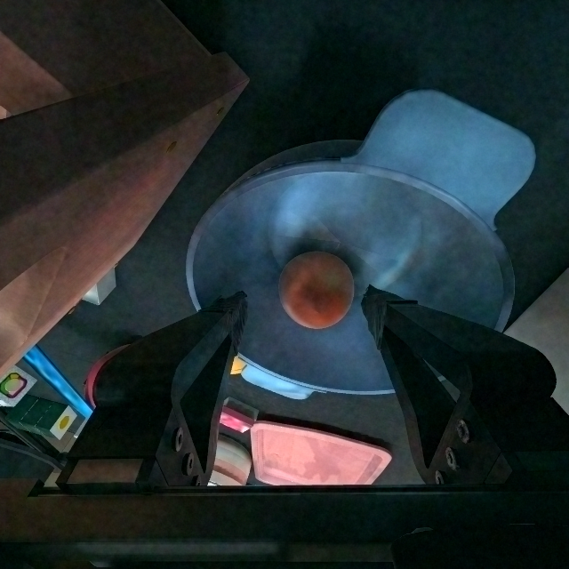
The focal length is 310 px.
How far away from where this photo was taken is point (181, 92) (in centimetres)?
8.0

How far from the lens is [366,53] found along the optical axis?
0.107 m

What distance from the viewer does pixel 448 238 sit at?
130mm

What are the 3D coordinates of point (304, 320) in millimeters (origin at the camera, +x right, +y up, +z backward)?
(10, -18, -151)

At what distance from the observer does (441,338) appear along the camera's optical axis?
83mm

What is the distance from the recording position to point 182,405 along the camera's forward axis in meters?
0.107

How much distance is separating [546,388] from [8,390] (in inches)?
19.92

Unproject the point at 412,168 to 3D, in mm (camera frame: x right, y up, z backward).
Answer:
(32, 29, -77)

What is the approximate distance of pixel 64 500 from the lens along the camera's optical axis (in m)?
0.060

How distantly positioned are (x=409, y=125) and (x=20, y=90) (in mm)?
83

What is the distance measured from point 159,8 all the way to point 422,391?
15.5cm

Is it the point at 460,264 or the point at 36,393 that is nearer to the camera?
the point at 460,264

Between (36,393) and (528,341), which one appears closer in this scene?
(528,341)

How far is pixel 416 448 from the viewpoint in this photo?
4.05 inches

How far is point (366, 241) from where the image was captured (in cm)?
15.3

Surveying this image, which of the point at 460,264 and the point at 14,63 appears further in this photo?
the point at 460,264

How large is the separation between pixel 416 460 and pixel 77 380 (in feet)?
1.324
